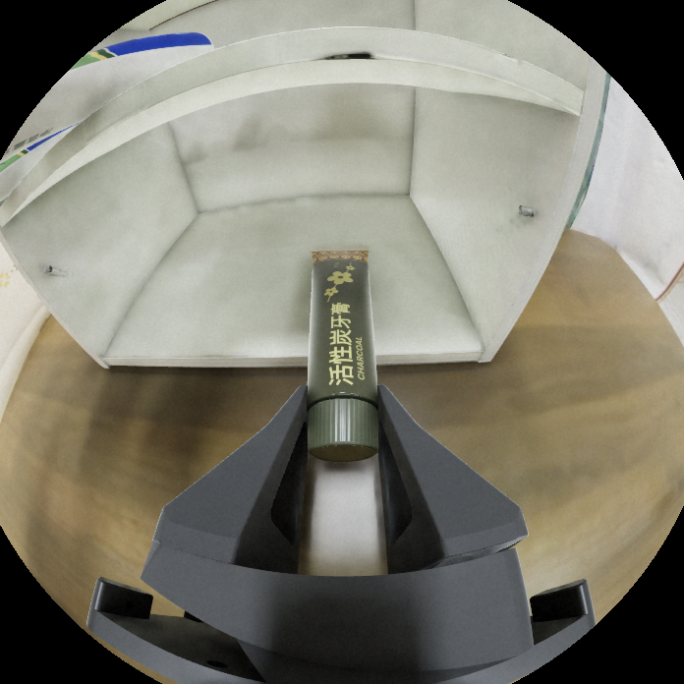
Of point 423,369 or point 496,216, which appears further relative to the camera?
point 423,369

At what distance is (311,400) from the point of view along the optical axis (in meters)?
0.098

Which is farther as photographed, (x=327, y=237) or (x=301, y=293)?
(x=327, y=237)

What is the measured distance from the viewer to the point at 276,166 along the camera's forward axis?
274 millimetres

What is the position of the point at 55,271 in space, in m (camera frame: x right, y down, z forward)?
(-0.212, -0.053, 0.106)

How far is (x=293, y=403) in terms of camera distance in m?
0.089

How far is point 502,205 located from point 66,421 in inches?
14.61

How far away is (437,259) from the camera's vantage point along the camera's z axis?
215 mm

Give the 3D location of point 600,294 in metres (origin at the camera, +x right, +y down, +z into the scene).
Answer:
(0.321, -0.059, 0.211)

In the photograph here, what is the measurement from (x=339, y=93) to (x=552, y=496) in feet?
1.324

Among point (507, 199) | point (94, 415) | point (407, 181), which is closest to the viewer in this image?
point (507, 199)

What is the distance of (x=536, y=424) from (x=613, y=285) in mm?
301

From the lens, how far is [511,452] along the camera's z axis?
12.6 centimetres

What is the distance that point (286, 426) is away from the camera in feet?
0.242

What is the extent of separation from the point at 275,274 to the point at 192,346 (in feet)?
0.291

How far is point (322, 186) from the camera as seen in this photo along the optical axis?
30.0 cm

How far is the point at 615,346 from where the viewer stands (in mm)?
165
